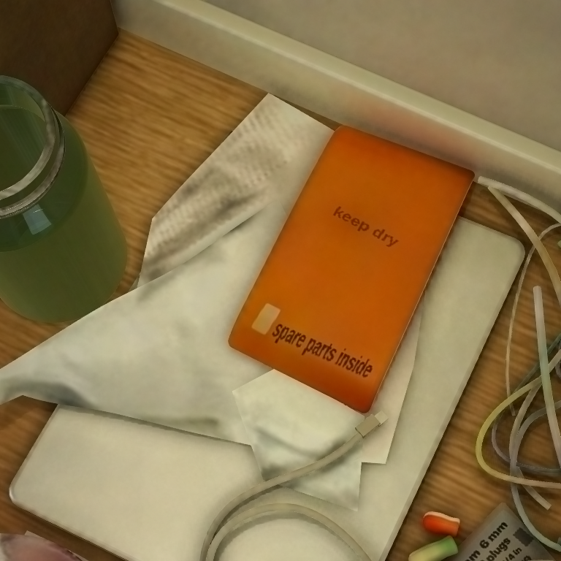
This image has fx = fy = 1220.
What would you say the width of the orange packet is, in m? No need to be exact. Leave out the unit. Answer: 0.10
